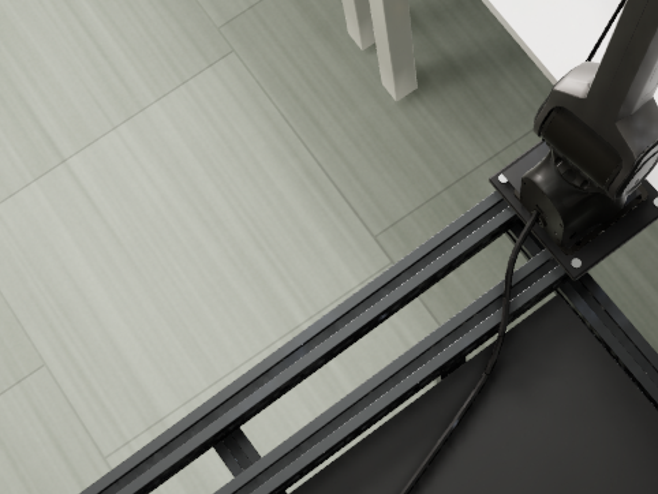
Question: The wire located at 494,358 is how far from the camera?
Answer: 1.28 m

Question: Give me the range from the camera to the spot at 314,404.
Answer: 2.05 m

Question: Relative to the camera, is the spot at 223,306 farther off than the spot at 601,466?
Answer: yep

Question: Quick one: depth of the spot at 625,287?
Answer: 2.06 m

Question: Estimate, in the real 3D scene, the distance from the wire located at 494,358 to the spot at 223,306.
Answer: 0.89 m

